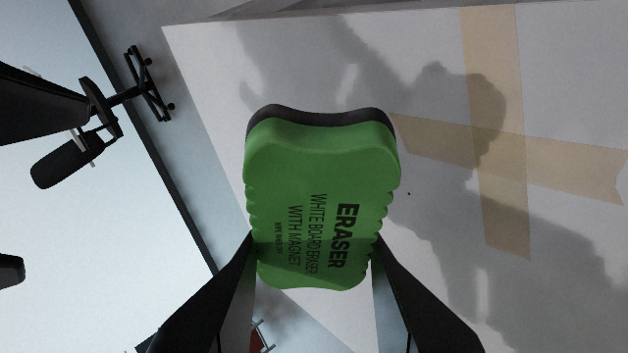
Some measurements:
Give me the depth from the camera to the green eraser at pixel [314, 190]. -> 15.6 centimeters.
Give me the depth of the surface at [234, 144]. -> 48.2 centimeters.
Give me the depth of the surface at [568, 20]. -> 14.8 centimeters.
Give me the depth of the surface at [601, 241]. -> 18.2 centimeters.
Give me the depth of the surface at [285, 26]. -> 28.5 centimeters.
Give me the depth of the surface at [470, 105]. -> 19.9 centimeters.
